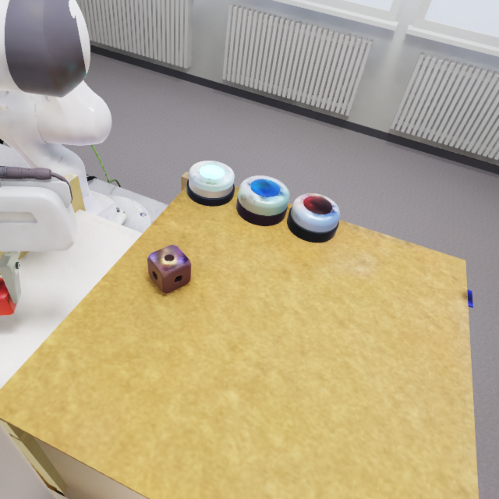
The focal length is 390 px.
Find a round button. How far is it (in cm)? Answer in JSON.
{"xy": [319, 206], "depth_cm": 51.7}
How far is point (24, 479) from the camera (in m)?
0.202
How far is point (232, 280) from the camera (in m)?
0.458
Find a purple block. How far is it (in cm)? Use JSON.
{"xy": [169, 263], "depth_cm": 41.5}
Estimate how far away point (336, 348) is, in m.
0.408
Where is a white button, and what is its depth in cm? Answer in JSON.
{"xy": [217, 178], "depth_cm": 54.0}
